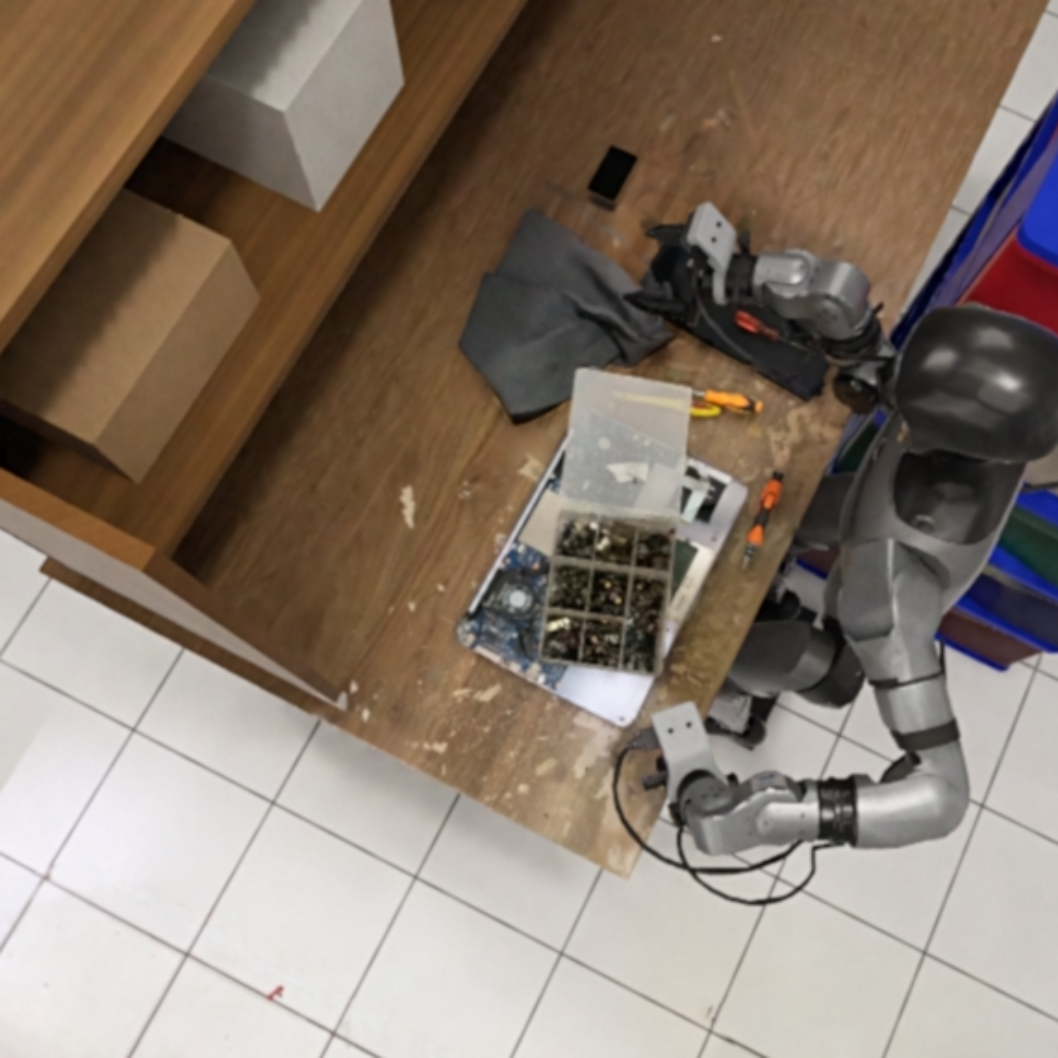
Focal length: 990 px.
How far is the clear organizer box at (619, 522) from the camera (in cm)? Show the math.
Physical span ≈ 14.5 cm
Opposite edges: (558, 515), (676, 530)
Span in pixels = √((676 − 558)² + (530 − 515)²) = 119 px
Distance = focal length × physical span ÷ span in pixels = 990 × 14.5 ÷ 119 = 120.6 cm
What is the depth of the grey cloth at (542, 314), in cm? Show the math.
Physical span ≈ 22.1 cm
Opposite edges: (472, 363), (617, 263)
Span in pixels = √((617 − 472)² + (363 − 263)²) = 176 px
Distance = focal length × physical span ÷ span in pixels = 990 × 22.1 ÷ 176 = 124.3 cm
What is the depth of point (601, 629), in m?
1.177
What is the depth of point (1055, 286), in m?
1.005
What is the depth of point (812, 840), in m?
0.923
